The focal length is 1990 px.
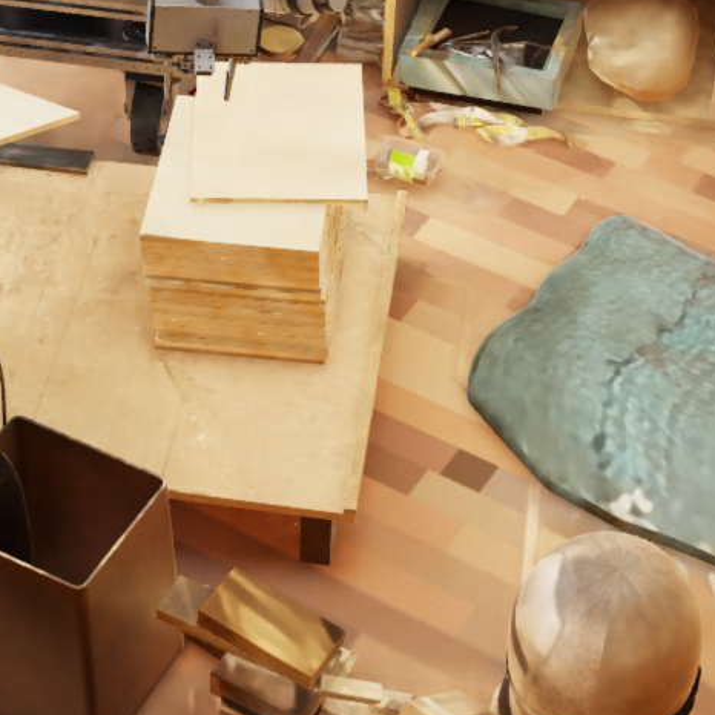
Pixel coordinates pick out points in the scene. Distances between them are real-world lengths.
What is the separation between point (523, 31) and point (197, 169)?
0.939 meters

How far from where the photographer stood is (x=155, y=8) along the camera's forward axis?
266.0 cm

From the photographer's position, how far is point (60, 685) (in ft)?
7.966

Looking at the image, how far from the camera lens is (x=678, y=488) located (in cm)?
282.6

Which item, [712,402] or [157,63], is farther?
[157,63]

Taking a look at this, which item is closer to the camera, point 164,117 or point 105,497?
point 105,497

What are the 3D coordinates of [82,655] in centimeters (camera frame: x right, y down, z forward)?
(-32.5, 35.2, 236.1)

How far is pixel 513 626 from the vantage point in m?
2.409

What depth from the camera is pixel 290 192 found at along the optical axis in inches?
109.61

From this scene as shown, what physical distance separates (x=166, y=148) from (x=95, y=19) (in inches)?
18.74

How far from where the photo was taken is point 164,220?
9.017 feet

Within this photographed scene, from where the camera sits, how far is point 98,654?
238.6 cm

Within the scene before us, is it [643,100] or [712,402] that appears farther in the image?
[643,100]

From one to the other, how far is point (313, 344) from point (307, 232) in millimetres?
182

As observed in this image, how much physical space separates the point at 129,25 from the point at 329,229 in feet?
1.962

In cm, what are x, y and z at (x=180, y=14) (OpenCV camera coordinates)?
(-23.9, -46.2, 267.2)

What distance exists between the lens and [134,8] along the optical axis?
10.070ft
